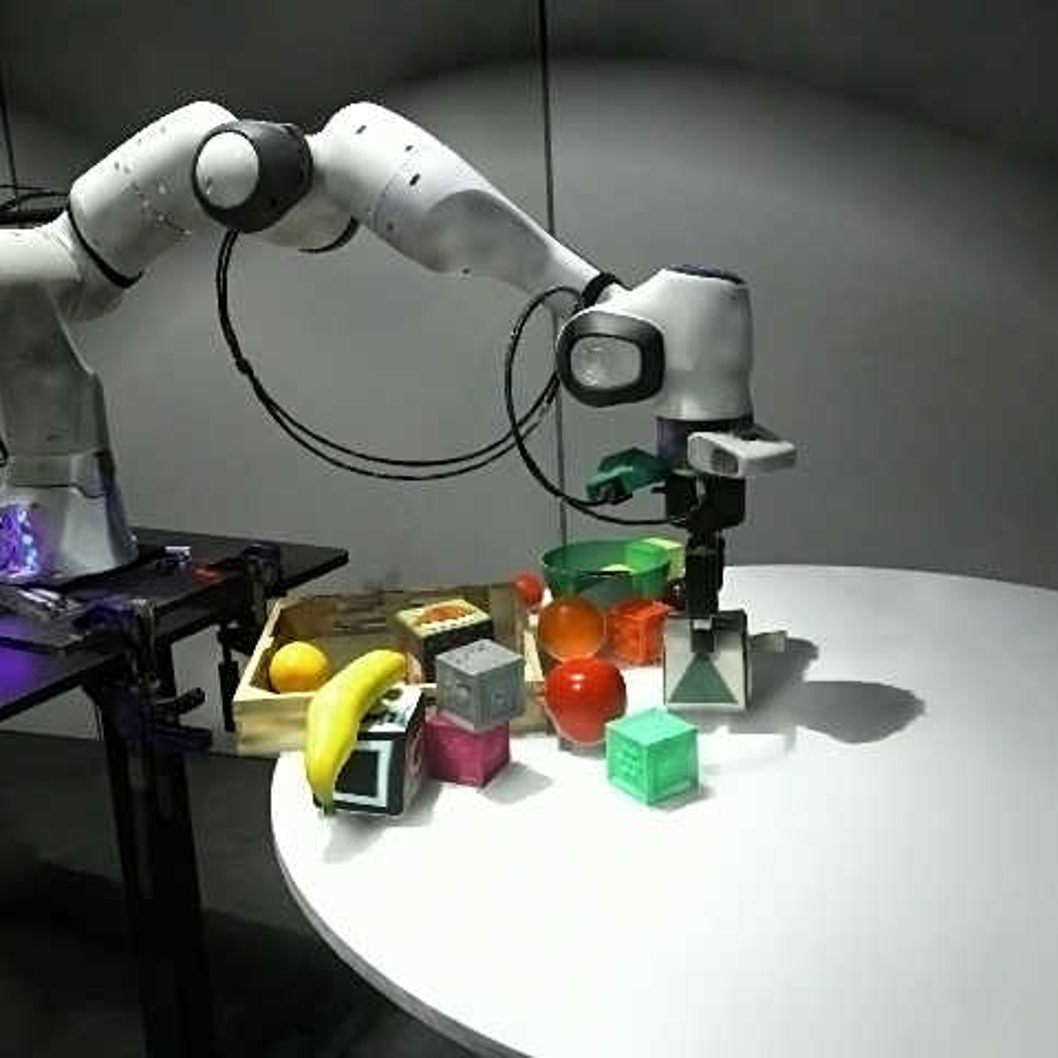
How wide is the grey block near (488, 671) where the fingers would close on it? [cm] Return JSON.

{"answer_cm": 7.4}

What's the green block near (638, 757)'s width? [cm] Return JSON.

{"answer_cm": 7.5}

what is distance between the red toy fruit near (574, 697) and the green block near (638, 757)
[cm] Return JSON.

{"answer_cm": 9.7}

